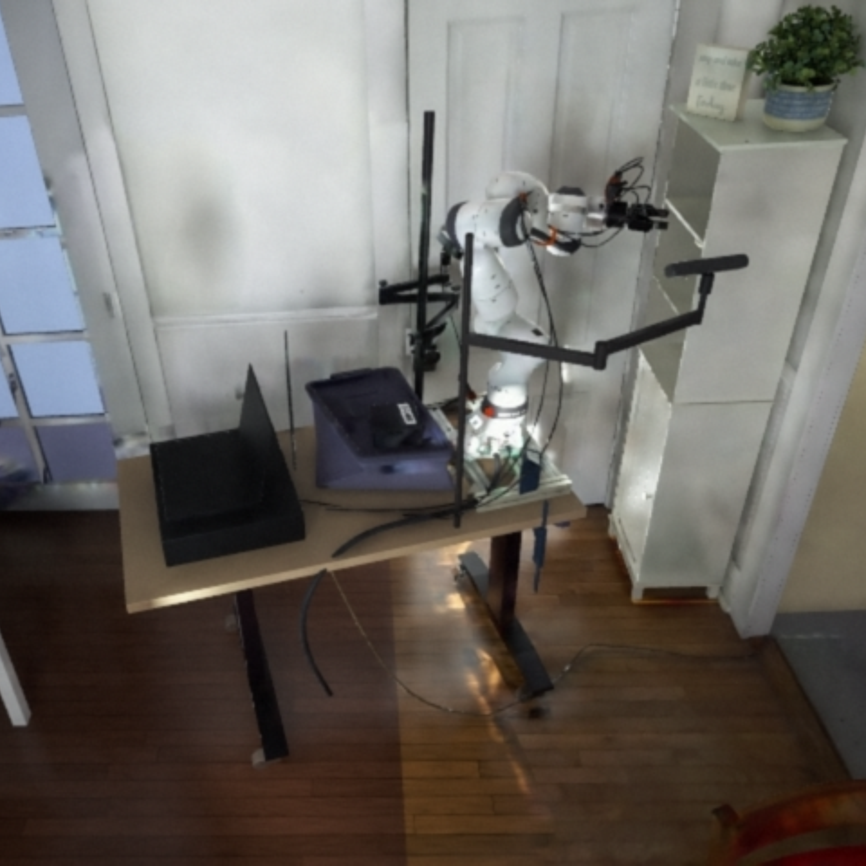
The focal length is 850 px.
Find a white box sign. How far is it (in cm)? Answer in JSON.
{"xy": [713, 67], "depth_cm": 223.1}
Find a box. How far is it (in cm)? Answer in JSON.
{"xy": [396, 415], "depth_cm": 227.3}
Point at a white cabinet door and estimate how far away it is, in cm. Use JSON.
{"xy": [626, 524], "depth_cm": 308.6}
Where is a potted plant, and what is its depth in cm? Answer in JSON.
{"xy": [809, 107], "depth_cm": 208.6}
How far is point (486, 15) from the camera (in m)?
2.41
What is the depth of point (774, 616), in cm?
281.1
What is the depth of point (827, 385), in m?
2.30
